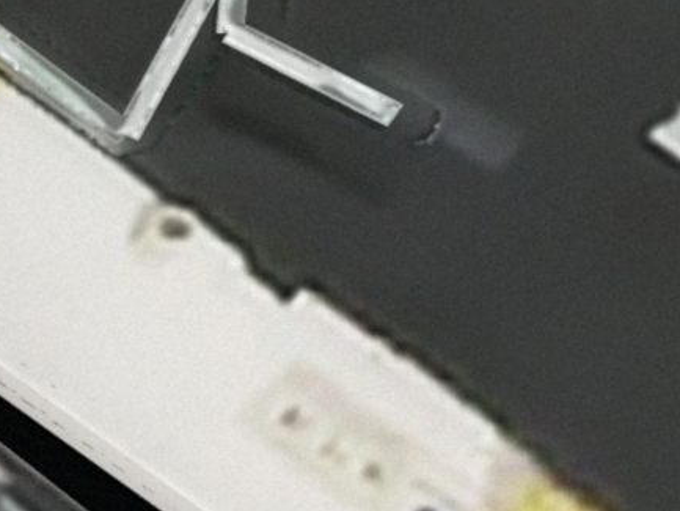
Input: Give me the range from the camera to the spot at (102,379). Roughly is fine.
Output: 32 in
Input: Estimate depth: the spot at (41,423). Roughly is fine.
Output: 32 in
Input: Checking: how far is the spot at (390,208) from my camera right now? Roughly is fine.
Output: 32 in
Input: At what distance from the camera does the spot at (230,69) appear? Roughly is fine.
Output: 32 in
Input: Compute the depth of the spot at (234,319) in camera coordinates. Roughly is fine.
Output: 32 in
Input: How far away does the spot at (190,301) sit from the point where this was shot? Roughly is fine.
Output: 32 in
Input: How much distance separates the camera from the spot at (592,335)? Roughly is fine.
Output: 31 in
